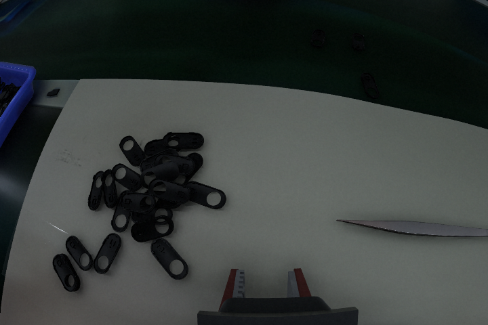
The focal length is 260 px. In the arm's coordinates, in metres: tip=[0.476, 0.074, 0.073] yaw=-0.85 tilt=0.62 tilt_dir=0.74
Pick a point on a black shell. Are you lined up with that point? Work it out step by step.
Black shell: at (199, 191)
Where the gripper would land if it went straight down: (265, 283)
Offset right in the image: about -0.046 m
Offset up in the image: about 0.062 m
Image right, in the arm's axes = (cos(yaw), sin(yaw)) = (cos(-0.85), sin(-0.85)) = (0.660, -0.751)
Image up, in the arm's axes = (-sin(yaw), cos(yaw)) = (0.751, 0.660)
Move = offset right * image right + offset up * image up = -0.046 * (0.660, -0.751) + 0.062 * (0.751, 0.660) = (0.016, 0.075) m
New position = tip + move = (0.476, 0.074) + (0.016, 0.075) = (0.492, 0.149) m
Length of the move = sqrt(0.016^2 + 0.075^2) = 0.077 m
Lined up (within 0.02 m)? 0.077 >= 0.02, so no
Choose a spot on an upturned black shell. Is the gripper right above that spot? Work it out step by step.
Upturned black shell: at (172, 168)
Where the gripper would land if it went straight down: (265, 283)
Offset right in the image: about -0.066 m
Offset up in the image: about 0.075 m
Image right, in the arm's axes = (cos(yaw), sin(yaw)) = (cos(-0.85), sin(-0.85)) = (0.660, -0.751)
Image up, in the arm's axes = (-sin(yaw), cos(yaw)) = (0.751, 0.660)
Move = offset right * image right + offset up * image up = -0.066 * (0.660, -0.751) + 0.075 * (0.751, 0.660) = (0.013, 0.099) m
New position = tip + move = (0.476, 0.074) + (0.013, 0.099) = (0.489, 0.173) m
Length of the move = sqrt(0.013^2 + 0.099^2) = 0.100 m
Lined up (within 0.02 m)? 0.100 >= 0.02, so no
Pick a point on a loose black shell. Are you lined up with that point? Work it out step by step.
Loose black shell: at (73, 241)
Where the gripper would land if it went straight down: (265, 283)
Offset right in the image: about -0.146 m
Offset up in the image: about 0.015 m
Image right, in the arm's axes = (cos(yaw), sin(yaw)) = (cos(-0.85), sin(-0.85)) = (0.660, -0.751)
Image up, in the arm's axes = (-sin(yaw), cos(yaw)) = (0.751, 0.660)
Move = offset right * image right + offset up * image up = -0.146 * (0.660, -0.751) + 0.015 * (0.751, 0.660) = (-0.085, 0.120) m
New position = tip + move = (0.476, 0.074) + (-0.085, 0.120) = (0.391, 0.194) m
Length of the move = sqrt((-0.085)^2 + 0.120^2) = 0.147 m
Lined up (within 0.02 m)? 0.147 >= 0.02, so no
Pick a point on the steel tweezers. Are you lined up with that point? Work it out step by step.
Steel tweezers: at (399, 225)
Where the gripper would land if it went straight down: (265, 283)
Offset right in the image: about 0.092 m
Offset up in the image: about 0.032 m
Image right, in the arm's axes = (cos(yaw), sin(yaw)) = (cos(-0.85), sin(-0.85)) = (0.660, -0.751)
Image up, in the arm's axes = (-sin(yaw), cos(yaw)) = (0.751, 0.660)
Move = offset right * image right + offset up * image up = 0.092 * (0.660, -0.751) + 0.032 * (0.751, 0.660) = (0.085, -0.048) m
New position = tip + move = (0.476, 0.074) + (0.085, -0.048) = (0.561, 0.026) m
Length of the move = sqrt(0.085^2 + (-0.048)^2) = 0.098 m
Lined up (within 0.02 m)? 0.098 >= 0.02, so no
